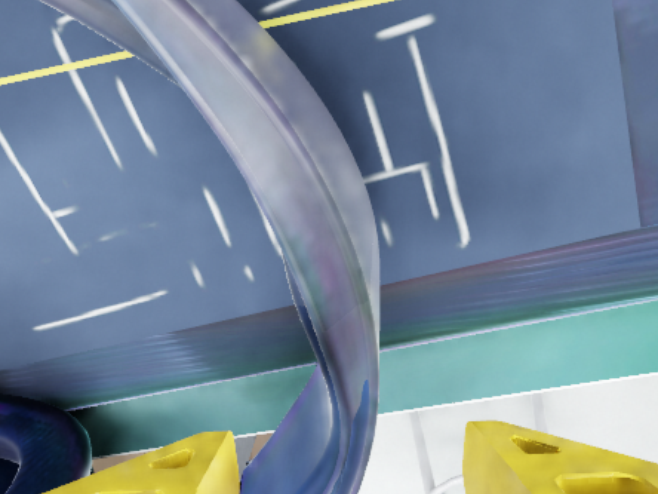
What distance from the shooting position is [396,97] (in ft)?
0.385

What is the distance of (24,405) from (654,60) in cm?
19.1

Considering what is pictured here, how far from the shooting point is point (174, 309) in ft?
0.492

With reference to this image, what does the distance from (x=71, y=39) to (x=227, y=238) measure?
59mm

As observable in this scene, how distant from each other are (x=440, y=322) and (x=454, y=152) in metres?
0.045

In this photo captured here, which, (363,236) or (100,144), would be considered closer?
(363,236)

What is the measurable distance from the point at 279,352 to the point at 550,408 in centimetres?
106.2

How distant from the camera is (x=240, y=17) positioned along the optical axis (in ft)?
0.321

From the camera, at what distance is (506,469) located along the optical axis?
75 mm

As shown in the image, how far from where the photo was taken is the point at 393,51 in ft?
0.372

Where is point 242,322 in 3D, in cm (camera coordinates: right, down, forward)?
(-2.4, 2.1, 14.9)

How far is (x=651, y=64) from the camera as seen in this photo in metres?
0.109

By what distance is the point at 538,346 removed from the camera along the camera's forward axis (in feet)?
0.473

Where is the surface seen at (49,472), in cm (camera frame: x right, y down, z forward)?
(-7.8, 6.3, 14.8)

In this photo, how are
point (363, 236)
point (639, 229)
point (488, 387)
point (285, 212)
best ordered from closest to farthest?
point (285, 212)
point (363, 236)
point (639, 229)
point (488, 387)

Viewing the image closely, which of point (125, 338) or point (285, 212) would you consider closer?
point (285, 212)

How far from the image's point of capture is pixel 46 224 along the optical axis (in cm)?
14.3
